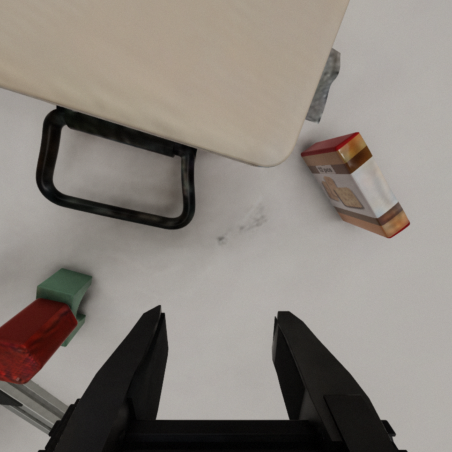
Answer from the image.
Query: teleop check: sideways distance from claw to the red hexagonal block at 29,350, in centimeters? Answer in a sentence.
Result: Laterally, the red hexagonal block at 29,350 lies away from the gripper tips by 12.5cm to the left.
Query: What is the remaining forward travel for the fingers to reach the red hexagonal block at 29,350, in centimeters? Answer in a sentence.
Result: Ignoring sideways offset, the red hexagonal block at 29,350 is ahead of the fingertips along the gripper's axis by 2.2cm.
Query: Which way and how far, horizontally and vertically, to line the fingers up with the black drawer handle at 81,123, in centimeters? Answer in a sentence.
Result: The in-plane displacement between the gripper axis and the black drawer handle at 81,123 amounts to 7.5cm to the left and 9.9cm up.
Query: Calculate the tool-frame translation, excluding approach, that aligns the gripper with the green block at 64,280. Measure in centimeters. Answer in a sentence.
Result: Aligning the claw with the green block at 64,280 in the gripper's own frame takes 13.7cm to the left and 2.3cm down.
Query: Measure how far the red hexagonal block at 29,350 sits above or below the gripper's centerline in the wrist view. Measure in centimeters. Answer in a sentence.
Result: Aligning the fingers with the red hexagonal block at 29,350, as seen in the wrist camera, takes a vertical move of 3.9cm down.
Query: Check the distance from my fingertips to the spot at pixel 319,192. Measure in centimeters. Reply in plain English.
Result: Straight-line range from the fingertips to the spot at pixel 319,192: 14.3cm.
